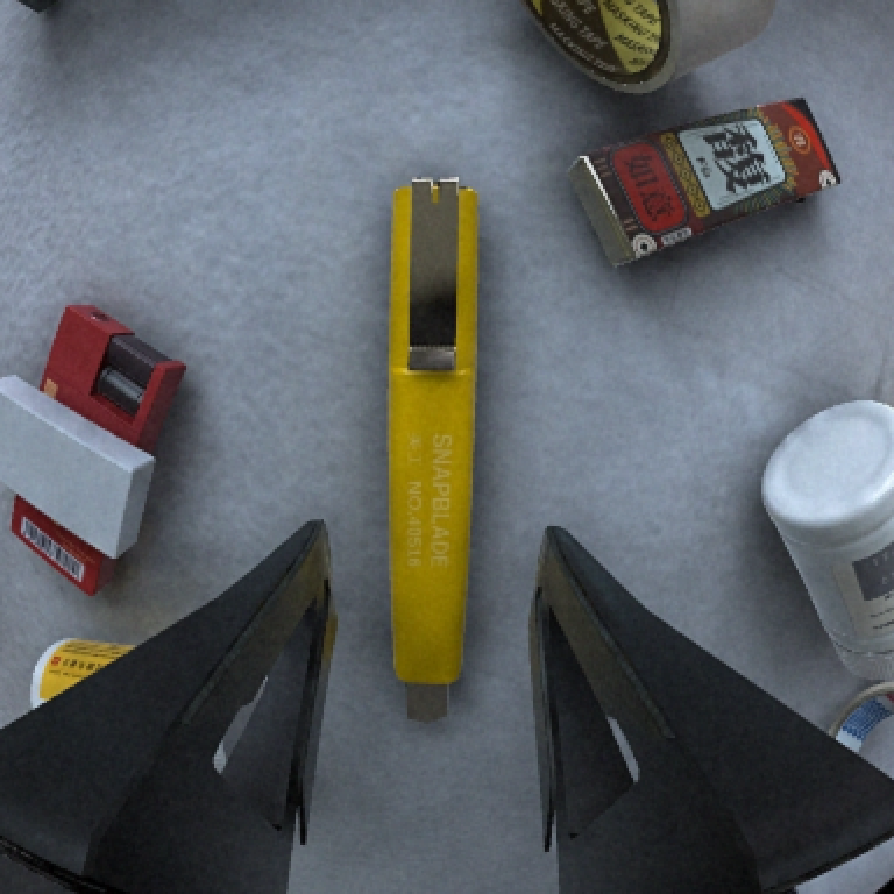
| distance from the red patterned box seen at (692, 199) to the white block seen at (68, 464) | 0.145 m |
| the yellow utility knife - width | 0.017 m |
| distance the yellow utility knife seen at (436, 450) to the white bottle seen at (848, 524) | 0.086 m |
